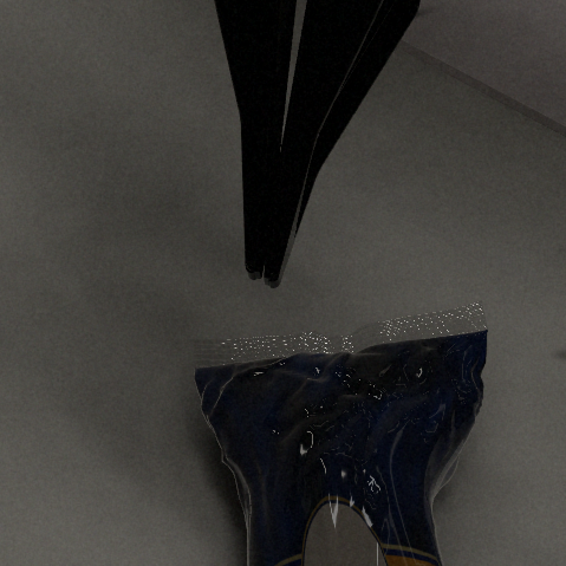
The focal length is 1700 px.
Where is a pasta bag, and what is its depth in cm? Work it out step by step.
Position in the image: (304, 473)
Edges: (224, 464), (471, 431)
Apparent size = sqrt((471 - 224)**2 + (464 - 431)**2) = 249 px
Actual size ~ 7.0 cm
Depth = focal length * actual size / apparent size = 1700 * 7.0 / 249 = 47.8 cm
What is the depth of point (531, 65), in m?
0.646
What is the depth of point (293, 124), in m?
0.352
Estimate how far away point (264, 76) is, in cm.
34.8
